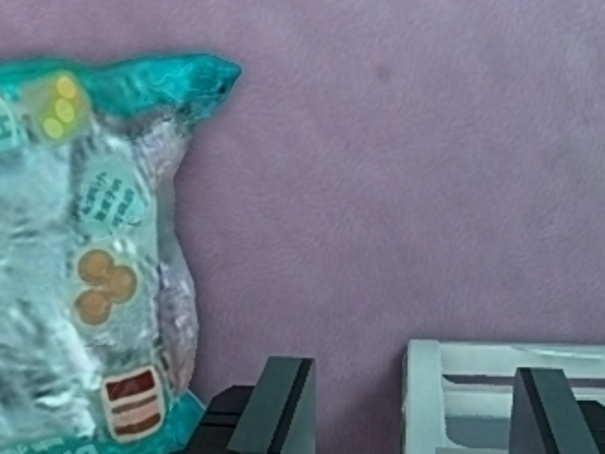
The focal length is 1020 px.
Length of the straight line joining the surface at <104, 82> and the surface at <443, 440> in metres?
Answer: Approximately 0.210 metres.
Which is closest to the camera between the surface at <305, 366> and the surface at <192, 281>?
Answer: The closer one is the surface at <305, 366>.
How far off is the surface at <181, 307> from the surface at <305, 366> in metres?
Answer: About 0.320 metres apart.
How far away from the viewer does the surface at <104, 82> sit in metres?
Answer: Somewhere near 0.448 metres.
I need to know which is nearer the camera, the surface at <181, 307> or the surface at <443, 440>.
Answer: Looks like the surface at <443, 440>.
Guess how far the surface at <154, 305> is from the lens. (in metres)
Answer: I'd estimate 0.451 metres.
